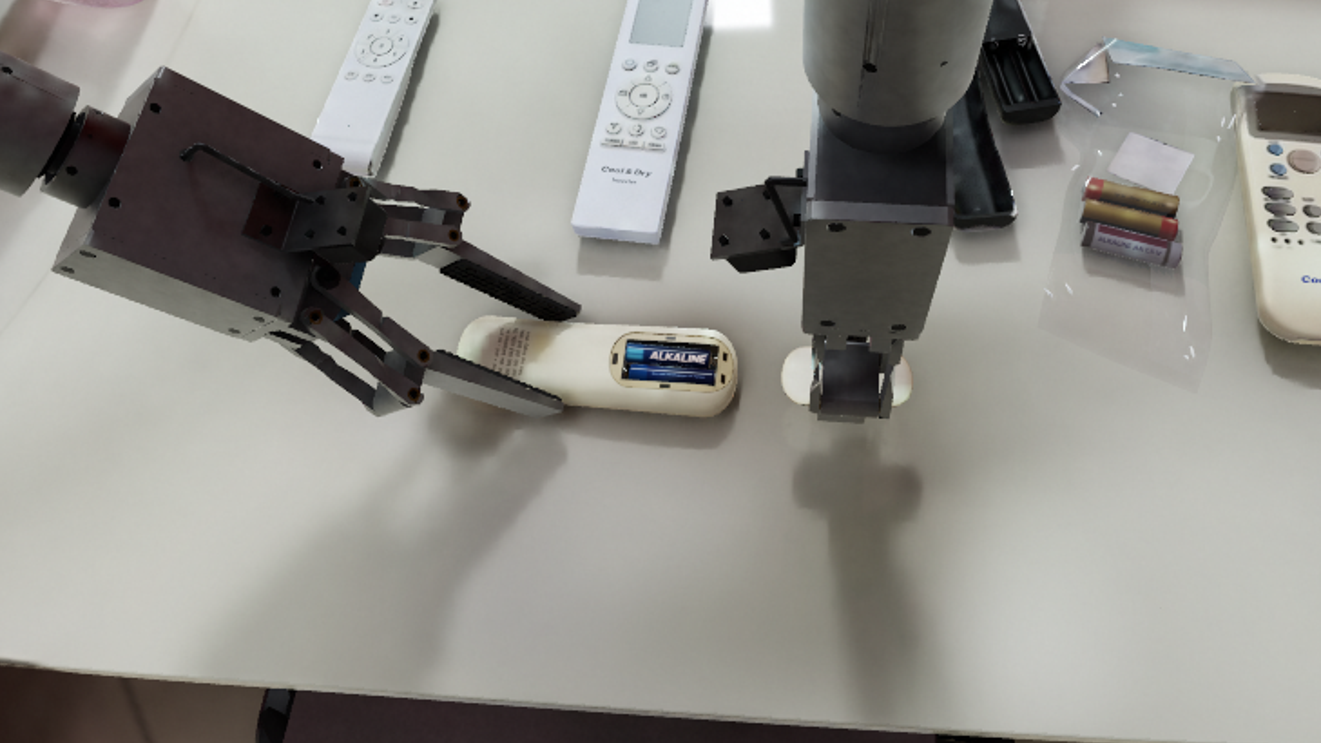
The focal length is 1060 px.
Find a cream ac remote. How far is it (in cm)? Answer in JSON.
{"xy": [1296, 274], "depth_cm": 53.1}
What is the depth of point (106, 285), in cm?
41.5
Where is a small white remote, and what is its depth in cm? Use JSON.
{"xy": [390, 26], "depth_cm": 66.0}
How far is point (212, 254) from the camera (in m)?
0.415
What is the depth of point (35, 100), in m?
0.380
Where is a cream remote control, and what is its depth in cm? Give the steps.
Position in the image: (511, 350)
Opposite edges: (594, 407), (599, 324)
Apparent size = sqrt((599 - 594)^2 + (407 - 324)^2) = 83 px
True size: about 4.3 cm
Depth = focal length * true size / apparent size = 1060 * 4.3 / 83 = 54.9 cm
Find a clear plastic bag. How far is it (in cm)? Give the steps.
Position in the image: (1129, 218)
Opposite edges: (1063, 199), (1219, 227)
Apparent size = sqrt((1219 - 1063)^2 + (227 - 199)^2) = 158 px
True size: about 8.0 cm
Depth = focal length * true size / apparent size = 1060 * 8.0 / 158 = 53.7 cm
